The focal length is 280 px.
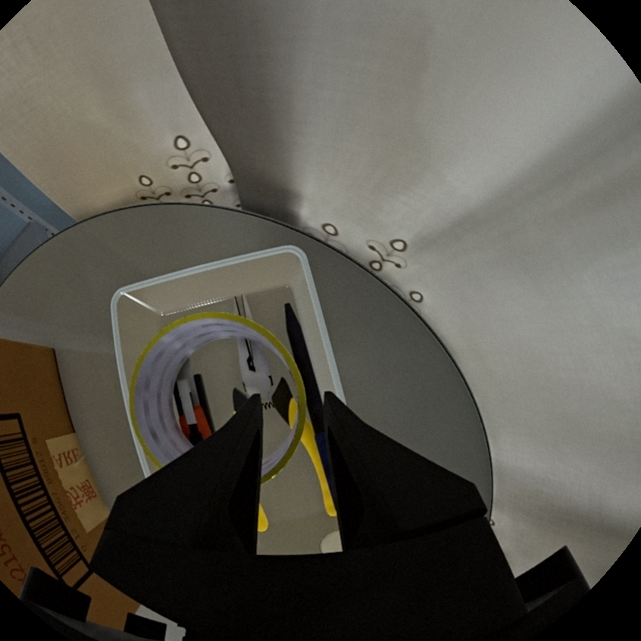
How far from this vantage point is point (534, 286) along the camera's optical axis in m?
0.092

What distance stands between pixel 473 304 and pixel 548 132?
10.7 centimetres

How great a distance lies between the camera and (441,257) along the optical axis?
14.3 cm

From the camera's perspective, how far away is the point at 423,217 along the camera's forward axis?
0.122m

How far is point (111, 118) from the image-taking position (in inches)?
3.97

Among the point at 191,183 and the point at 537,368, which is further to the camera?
the point at 191,183

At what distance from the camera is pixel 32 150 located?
0.280 ft

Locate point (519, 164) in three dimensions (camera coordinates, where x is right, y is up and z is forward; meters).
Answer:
(0.066, 0.049, 0.065)

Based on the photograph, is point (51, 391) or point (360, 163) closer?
point (360, 163)

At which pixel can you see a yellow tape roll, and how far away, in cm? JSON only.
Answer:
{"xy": [150, 425], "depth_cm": 11.6}

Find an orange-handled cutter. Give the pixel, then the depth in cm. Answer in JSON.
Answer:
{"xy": [201, 425], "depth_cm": 15.2}

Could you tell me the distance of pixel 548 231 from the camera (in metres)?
0.071

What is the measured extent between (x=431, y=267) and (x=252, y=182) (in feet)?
0.402

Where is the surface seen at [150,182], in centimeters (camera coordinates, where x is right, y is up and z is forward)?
(-13.6, 11.0, 17.6)

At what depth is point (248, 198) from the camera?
7.48 inches

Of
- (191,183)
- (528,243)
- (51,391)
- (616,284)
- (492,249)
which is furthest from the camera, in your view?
(191,183)

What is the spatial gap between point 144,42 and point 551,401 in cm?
28.4

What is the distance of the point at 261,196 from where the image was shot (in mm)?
180

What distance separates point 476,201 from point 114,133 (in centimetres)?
20.6
